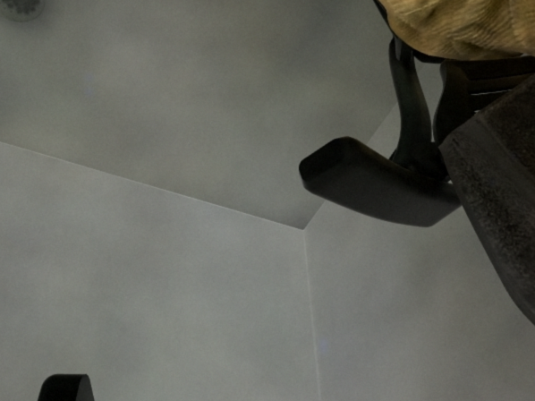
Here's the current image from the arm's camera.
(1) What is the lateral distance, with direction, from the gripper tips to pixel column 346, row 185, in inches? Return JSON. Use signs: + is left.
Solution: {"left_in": -2.0}
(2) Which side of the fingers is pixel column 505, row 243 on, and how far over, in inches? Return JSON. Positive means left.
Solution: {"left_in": -7.0}
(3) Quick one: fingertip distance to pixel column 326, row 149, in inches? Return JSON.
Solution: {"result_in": 13.3}
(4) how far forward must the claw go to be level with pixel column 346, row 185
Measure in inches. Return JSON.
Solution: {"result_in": 11.9}
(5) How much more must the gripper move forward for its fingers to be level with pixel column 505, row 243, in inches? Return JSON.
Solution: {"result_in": 12.1}
